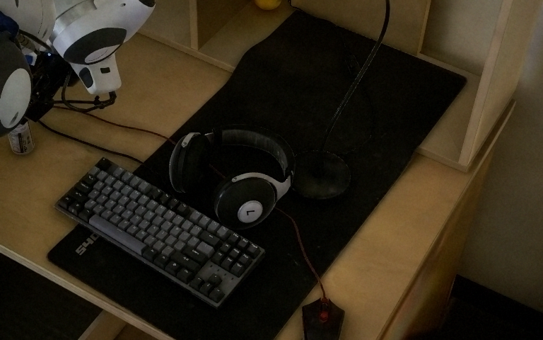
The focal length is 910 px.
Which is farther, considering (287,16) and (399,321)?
(287,16)

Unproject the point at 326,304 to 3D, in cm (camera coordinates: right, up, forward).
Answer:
(8.7, -21.3, 143.5)

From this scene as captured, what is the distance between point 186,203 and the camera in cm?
160.2

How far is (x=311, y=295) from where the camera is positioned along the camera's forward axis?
1483mm

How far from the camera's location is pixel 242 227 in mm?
1544

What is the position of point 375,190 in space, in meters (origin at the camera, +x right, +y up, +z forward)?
(0.187, -0.038, 1.636)

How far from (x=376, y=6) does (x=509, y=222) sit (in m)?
0.638

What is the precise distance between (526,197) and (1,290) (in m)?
1.351

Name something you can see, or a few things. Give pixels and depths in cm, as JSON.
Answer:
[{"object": "black computer mouse", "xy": [320, 326], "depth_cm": 139.7}, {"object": "black headphones", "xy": [255, 199], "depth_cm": 151.6}, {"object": "black gooseneck microphone", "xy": [322, 168], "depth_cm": 161.2}]

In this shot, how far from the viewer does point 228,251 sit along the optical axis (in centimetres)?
149.2

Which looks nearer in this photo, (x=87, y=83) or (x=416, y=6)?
(x=87, y=83)

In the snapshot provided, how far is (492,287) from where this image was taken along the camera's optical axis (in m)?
2.308

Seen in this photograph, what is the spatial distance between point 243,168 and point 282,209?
0.119 meters

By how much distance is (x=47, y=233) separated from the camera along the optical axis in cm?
155.3

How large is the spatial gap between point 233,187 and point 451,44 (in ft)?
2.098

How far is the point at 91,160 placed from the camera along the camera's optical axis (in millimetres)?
1670

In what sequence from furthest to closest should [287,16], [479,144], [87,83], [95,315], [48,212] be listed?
[95,315] → [287,16] → [479,144] → [48,212] → [87,83]

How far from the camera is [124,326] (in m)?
1.616
